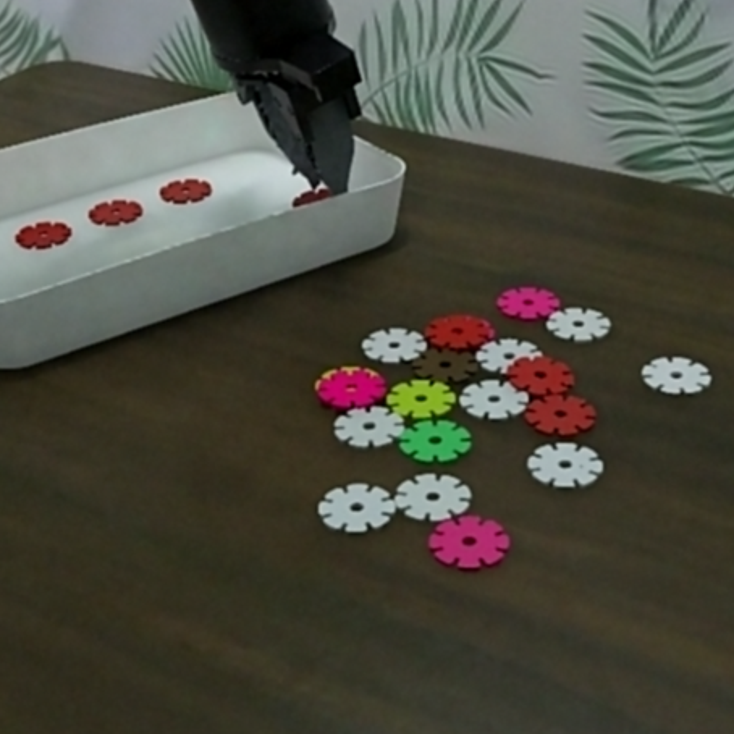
Is the gap between the camera and point (670,350) smaller than 30 cm?
No

Pick the farther one: the pink snowflake block at (492,539) or the white snowflake block at (692,375). Answer in a sentence.
Between the pink snowflake block at (492,539) and the white snowflake block at (692,375), the more distant from the lens is the white snowflake block.

Is point (125,191) or is the white storage tray at (99,298) the farther one from the camera? Answer in a sentence.
Checking point (125,191) against the white storage tray at (99,298), the farther from the camera turns out to be point (125,191).

What's the spatial distance between the pink snowflake block at (492,539) and the white snowflake block at (692,375) in centimeters? Answer in a sentence.
A straight line from the pink snowflake block at (492,539) to the white snowflake block at (692,375) would be 15.6 cm long.

By what amount is point (544,325) deeper than point (4,626) in centimeters? Answer in a sentence.
Along the depth axis, point (544,325) lies beyond point (4,626) by 17.4 cm.

How far away from the viewer does point (649,240) sit in centimeters? Answer in a sentence.
From the viewpoint of this photo, point (649,240) is 74.8 cm away.

Quick one: point (291,62) nearer the lens than point (505,198)?
Yes

Give the 3D distance separating point (544,325) and the white storage tray at (99,298). Give it in centimeters. Answer in a sentence.
The distance of point (544,325) from the white storage tray at (99,298) is about 22.4 cm.

